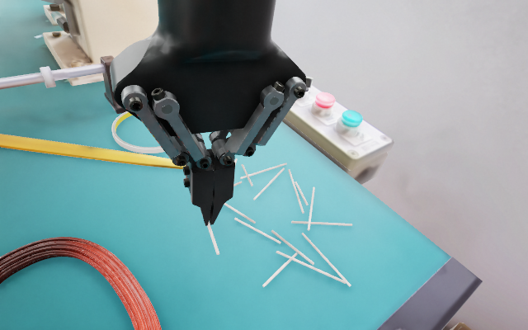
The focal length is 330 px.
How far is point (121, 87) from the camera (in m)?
0.135
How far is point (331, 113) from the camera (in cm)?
40.5
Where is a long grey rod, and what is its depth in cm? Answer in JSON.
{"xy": [21, 80], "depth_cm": 31.6}
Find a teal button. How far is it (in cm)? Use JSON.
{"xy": [350, 118], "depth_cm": 36.9}
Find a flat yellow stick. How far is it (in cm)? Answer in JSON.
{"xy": [110, 153], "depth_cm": 32.3}
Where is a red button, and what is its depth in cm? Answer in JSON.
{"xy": [327, 101], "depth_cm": 39.2}
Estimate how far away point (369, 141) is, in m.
0.380
